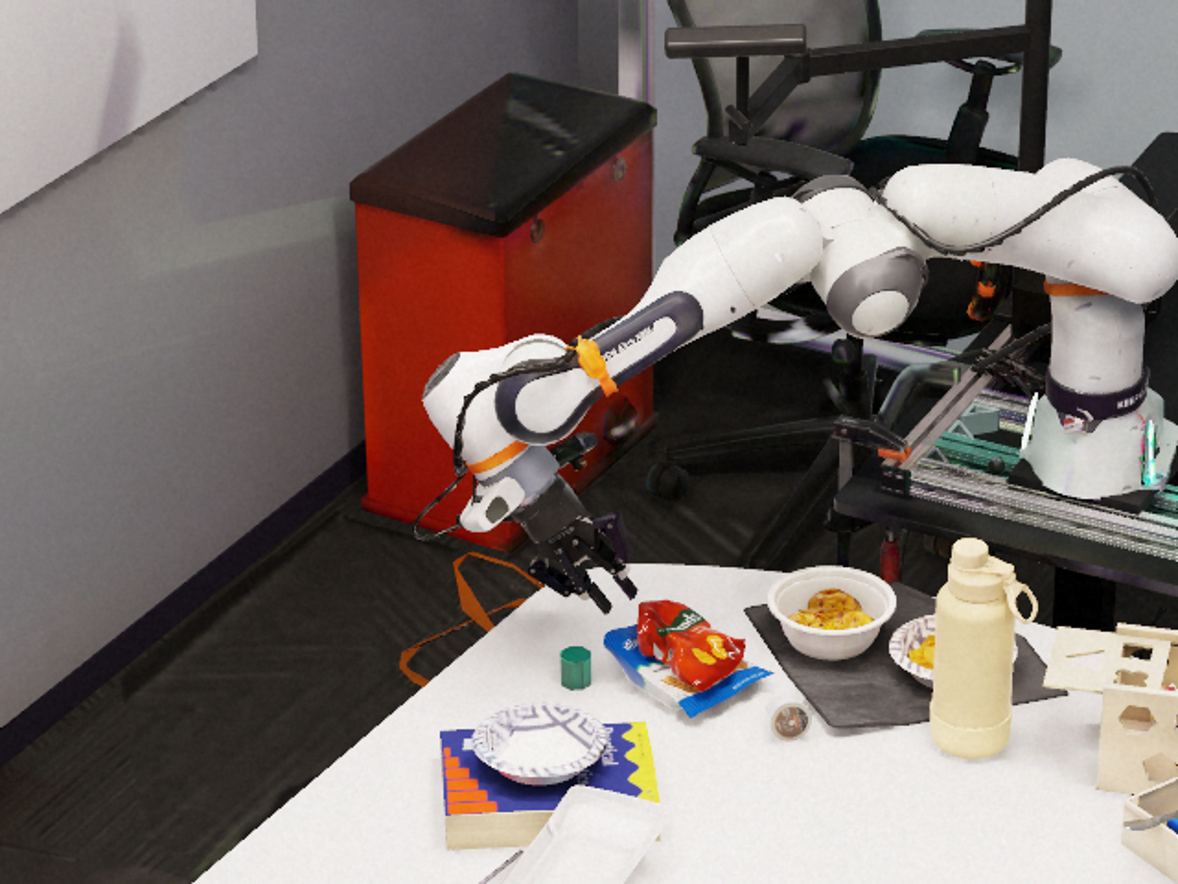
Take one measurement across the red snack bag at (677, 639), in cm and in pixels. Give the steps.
True size ≈ 12.9 cm
Edge pixels: (638, 617), (732, 671)
Size in pixels = √((732 - 638)² + (671 - 617)²) = 108 px
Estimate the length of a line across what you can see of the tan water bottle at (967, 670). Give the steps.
True size ≈ 9.0 cm
Edge pixels: (933, 669), (1012, 673)
Size in pixels = √((1012 - 933)² + (673 - 669)²) = 79 px
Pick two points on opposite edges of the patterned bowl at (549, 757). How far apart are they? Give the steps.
True size ≈ 15.3 cm
Edge pixels: (471, 743), (606, 743)
Size in pixels = 606 - 471 = 135 px
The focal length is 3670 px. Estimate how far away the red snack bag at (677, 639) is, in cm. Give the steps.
Depth = focal length × true size / size in pixels = 3670 × 12.9 / 108 = 438.4 cm
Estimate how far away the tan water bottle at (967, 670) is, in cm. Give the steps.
Depth = focal length × true size / size in pixels = 3670 × 9.0 / 79 = 418.1 cm
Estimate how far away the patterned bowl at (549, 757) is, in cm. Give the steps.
Depth = focal length × true size / size in pixels = 3670 × 15.3 / 135 = 415.9 cm
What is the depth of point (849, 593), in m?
4.51
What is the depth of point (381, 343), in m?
6.06
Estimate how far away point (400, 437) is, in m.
6.13
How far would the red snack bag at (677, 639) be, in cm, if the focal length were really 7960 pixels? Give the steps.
Depth = focal length × true size / size in pixels = 7960 × 12.9 / 108 = 950.8 cm
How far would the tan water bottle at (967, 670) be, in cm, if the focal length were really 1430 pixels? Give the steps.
Depth = focal length × true size / size in pixels = 1430 × 9.0 / 79 = 162.9 cm
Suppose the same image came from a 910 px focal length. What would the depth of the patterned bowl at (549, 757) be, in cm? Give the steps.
Depth = focal length × true size / size in pixels = 910 × 15.3 / 135 = 103.1 cm
